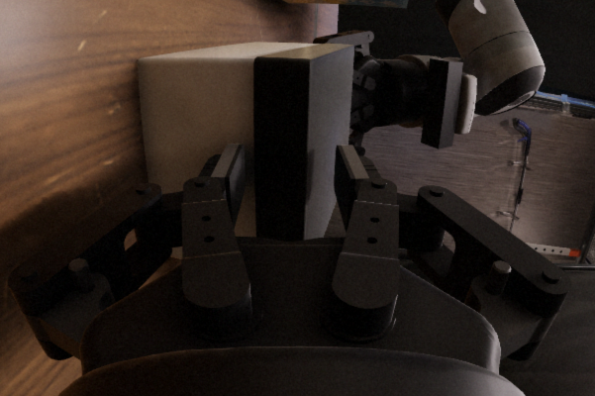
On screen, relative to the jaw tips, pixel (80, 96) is higher.
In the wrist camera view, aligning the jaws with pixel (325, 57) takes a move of 1.7 centimetres to the right and 4.4 centimetres up.
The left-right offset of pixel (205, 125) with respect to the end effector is 3.7 centimetres to the left.
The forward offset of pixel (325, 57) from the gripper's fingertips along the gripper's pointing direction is 2.6 centimetres.
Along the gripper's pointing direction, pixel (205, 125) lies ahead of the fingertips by 1.1 centimetres.
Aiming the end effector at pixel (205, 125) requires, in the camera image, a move up.
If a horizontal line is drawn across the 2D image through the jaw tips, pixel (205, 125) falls above it.
